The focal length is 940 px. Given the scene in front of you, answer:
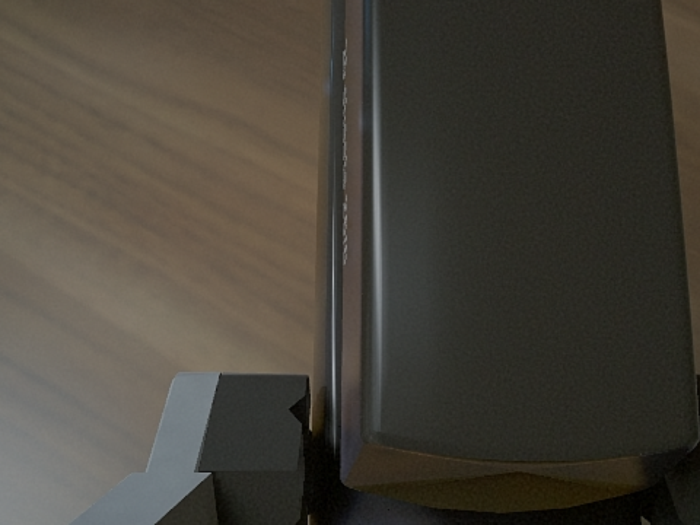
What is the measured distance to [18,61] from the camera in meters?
0.297

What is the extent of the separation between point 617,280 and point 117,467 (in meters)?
0.189

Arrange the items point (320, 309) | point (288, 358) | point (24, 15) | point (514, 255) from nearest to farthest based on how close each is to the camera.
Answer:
point (514, 255), point (320, 309), point (288, 358), point (24, 15)

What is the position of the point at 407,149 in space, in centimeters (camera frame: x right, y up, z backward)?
(0.5, 1.0, -8.3)

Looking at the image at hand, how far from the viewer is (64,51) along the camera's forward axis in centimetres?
29.8

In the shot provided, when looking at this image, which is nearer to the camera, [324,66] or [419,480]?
[419,480]

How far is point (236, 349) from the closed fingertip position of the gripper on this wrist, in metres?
0.151

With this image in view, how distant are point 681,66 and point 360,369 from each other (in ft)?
0.794

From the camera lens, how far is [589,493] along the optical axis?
3.58 inches

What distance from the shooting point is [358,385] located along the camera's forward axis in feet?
0.265

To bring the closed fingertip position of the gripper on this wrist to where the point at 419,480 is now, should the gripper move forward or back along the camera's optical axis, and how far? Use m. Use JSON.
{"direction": "back", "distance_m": 0.021}

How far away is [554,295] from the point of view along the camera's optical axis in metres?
0.079

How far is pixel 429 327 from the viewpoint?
78 millimetres

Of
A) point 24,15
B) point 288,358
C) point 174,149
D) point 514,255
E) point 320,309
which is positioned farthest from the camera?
point 24,15

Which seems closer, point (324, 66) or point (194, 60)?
point (324, 66)

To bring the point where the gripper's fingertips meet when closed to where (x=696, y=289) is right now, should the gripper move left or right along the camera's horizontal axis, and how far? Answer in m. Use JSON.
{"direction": "right", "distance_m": 0.081}

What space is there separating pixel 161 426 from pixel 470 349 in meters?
0.035

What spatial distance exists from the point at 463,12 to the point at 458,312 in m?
0.028

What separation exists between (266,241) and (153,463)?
0.586ft

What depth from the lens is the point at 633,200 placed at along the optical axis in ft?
0.268

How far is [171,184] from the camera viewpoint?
0.276m

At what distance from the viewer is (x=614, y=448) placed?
76mm

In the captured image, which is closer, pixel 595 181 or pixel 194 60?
pixel 595 181

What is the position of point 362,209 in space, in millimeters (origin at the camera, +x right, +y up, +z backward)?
(1, 5, -83)

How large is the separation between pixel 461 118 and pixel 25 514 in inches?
7.66

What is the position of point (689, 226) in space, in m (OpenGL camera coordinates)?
(0.096, 0.010, -0.264)

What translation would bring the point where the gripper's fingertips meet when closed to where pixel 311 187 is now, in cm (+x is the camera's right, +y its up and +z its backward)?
(-2.6, 3.9, -16.5)
